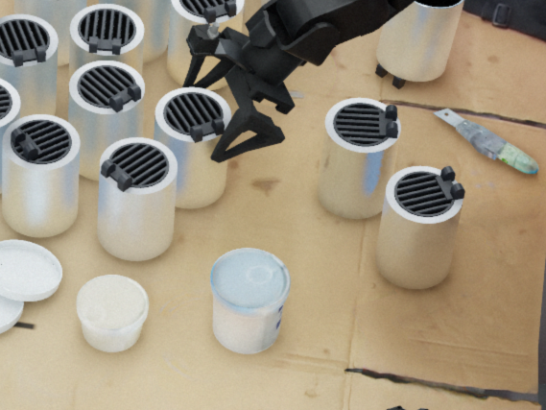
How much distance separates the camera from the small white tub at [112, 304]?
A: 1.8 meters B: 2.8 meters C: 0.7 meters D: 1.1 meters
B
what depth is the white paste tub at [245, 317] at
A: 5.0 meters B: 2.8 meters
B
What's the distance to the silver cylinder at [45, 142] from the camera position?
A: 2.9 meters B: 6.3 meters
A
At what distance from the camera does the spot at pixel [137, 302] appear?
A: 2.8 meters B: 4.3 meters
A
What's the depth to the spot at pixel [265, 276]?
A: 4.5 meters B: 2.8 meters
B
